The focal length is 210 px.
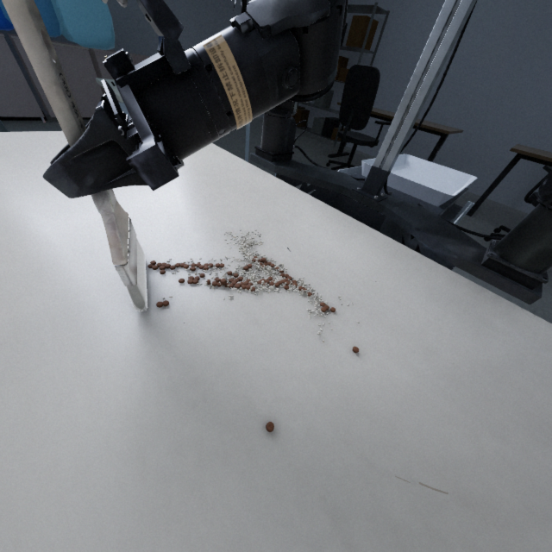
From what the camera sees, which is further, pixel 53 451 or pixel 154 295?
pixel 154 295

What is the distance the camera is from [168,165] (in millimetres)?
127

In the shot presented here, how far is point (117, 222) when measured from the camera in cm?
19.9

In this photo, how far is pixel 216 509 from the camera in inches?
5.74

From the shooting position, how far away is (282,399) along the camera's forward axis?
0.200 m

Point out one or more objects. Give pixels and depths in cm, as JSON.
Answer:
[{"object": "paint brush", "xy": [39, 35], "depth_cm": 12.0}]

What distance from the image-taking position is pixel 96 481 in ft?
0.482

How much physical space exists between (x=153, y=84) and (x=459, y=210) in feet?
2.897

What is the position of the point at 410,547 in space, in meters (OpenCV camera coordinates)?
(0.094, 0.188, 0.146)

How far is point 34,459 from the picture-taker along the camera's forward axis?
0.493 feet

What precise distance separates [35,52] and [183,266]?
0.212 metres

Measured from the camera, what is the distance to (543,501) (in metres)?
0.174

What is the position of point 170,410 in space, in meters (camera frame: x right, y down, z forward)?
(-0.091, 0.116, 0.181)

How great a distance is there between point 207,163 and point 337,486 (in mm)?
695

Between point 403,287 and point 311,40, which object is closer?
point 311,40

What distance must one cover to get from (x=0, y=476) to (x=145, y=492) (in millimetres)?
97

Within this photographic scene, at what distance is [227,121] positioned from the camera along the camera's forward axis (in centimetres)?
17.2

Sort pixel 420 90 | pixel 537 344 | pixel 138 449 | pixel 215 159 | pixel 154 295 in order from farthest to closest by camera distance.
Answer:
pixel 215 159
pixel 420 90
pixel 537 344
pixel 154 295
pixel 138 449
